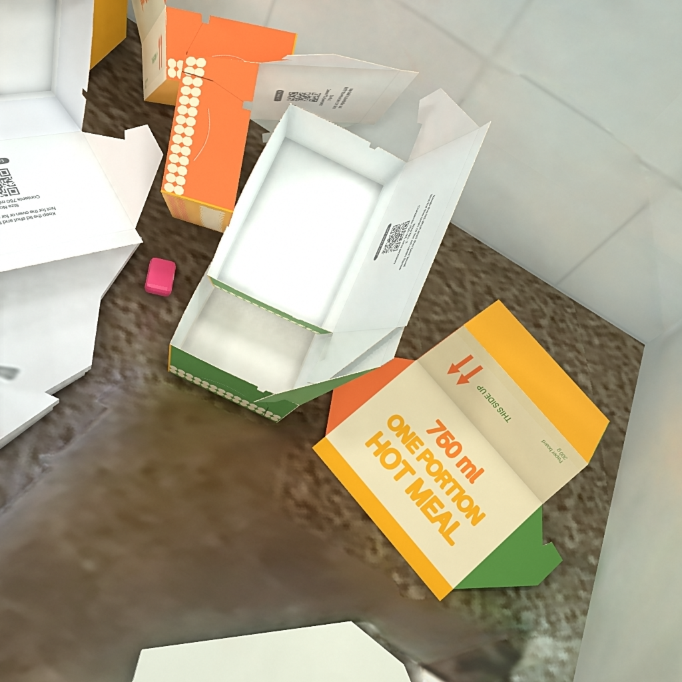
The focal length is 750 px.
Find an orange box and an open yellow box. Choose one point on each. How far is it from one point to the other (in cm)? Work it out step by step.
Orange box: pixel (214, 140), depth ≈ 55.9 cm
Open yellow box: pixel (433, 492), depth ≈ 65.0 cm
Offset across the image ≈ 33.1 cm
Depth offset = 65.0 - 55.9 = 9.1 cm
Straight-line distance = sqrt(offset across the image^2 + depth offset^2) = sqrt(33.1^2 + 9.1^2) = 34.3 cm
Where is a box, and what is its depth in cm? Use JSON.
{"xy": [350, 212], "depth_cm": 69.9}
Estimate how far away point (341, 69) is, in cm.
57.6
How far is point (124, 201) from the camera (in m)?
0.601
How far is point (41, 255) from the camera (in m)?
0.546
